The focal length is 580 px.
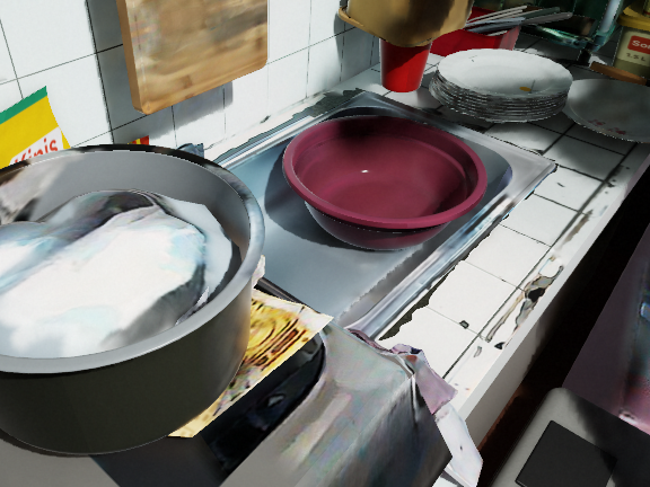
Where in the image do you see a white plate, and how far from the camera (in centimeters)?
(629, 109), 115.6 centimeters

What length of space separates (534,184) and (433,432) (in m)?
0.57

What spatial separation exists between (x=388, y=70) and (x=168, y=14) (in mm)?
593

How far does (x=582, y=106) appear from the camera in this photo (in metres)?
1.16

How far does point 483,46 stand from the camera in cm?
125.7

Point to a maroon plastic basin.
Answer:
(411, 167)

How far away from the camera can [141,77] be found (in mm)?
652

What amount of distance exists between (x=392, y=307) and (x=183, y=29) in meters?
0.41

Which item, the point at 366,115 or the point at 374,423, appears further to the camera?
the point at 366,115

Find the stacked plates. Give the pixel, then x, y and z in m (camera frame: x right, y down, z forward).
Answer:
(480,68), at (0.300, -0.340, 1.152)

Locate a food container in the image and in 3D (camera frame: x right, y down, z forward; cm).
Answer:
[632,55], at (64.9, -39.8, 128.3)

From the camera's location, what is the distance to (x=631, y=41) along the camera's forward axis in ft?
4.16

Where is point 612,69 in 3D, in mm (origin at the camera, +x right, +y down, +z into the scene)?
(598, -364, 1262)

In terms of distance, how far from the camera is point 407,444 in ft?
1.48

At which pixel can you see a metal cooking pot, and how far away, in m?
(147,242), 0.377 m

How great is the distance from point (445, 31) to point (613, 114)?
1.208ft

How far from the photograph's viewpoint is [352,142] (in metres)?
1.08

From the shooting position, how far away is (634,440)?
1362 millimetres

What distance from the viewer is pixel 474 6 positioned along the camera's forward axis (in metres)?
1.38

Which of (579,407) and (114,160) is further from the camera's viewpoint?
(579,407)

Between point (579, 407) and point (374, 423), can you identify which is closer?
point (374, 423)

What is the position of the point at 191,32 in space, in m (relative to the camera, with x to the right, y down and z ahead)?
(-0.160, -0.252, 0.683)
